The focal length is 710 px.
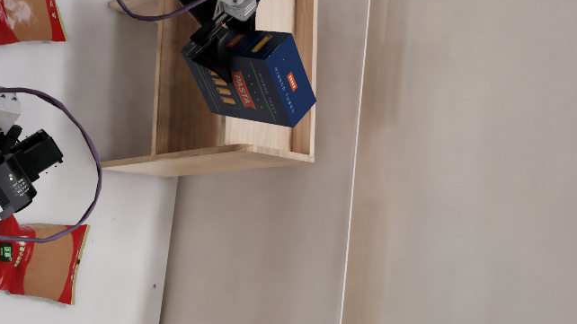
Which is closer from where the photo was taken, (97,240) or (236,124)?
(236,124)

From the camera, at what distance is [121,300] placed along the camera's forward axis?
165.7 cm

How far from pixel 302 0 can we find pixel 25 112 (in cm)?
63.8

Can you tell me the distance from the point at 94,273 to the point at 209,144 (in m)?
0.393

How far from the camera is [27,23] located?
1.471 m

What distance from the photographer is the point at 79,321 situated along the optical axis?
157.1cm

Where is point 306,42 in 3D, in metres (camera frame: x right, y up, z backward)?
(0.036, 0.250, -1.490)

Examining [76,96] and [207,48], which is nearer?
[207,48]

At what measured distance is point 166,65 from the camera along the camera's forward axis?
60.17 inches

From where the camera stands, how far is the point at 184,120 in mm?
1554

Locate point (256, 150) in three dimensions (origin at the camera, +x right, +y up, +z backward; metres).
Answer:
(-0.060, 0.022, -1.333)

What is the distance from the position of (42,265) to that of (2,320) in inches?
5.43

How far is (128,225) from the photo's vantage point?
168.7 cm

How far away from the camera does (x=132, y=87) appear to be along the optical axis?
1.723 meters

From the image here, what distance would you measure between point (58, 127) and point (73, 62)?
0.516 ft

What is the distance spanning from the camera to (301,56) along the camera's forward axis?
4.899ft

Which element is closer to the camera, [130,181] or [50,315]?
[50,315]

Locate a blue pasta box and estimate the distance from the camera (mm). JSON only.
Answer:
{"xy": [262, 62], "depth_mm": 1112}
